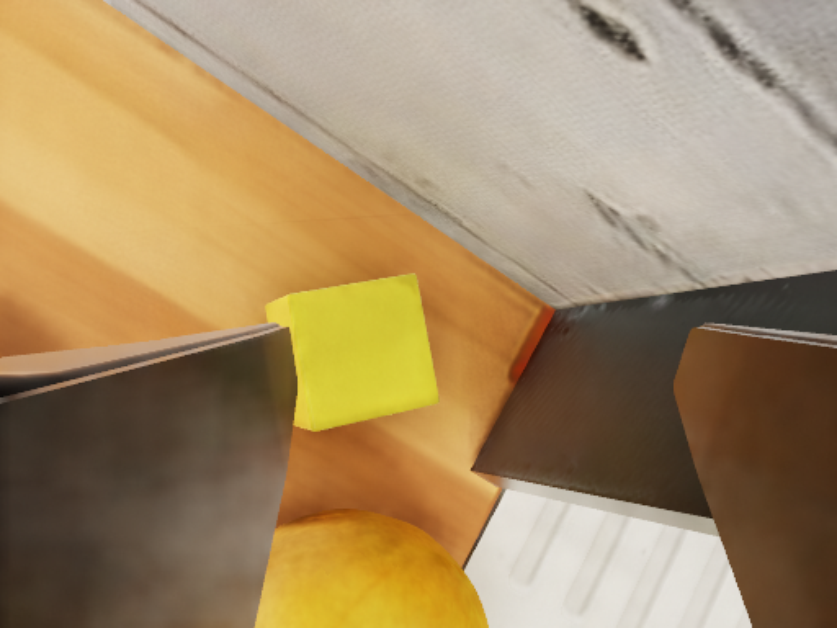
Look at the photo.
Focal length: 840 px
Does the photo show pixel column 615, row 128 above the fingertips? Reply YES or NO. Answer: YES
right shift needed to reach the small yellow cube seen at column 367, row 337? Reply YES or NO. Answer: NO
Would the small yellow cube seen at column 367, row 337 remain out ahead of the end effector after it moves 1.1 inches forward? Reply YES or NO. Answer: YES
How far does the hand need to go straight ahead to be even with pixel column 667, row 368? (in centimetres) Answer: 4 centimetres
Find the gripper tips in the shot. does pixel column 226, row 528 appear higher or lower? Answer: lower
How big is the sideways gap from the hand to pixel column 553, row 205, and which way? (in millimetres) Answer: 19 millimetres right
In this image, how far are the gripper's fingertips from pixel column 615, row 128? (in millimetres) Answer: 51 millimetres
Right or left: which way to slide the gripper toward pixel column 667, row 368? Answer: right
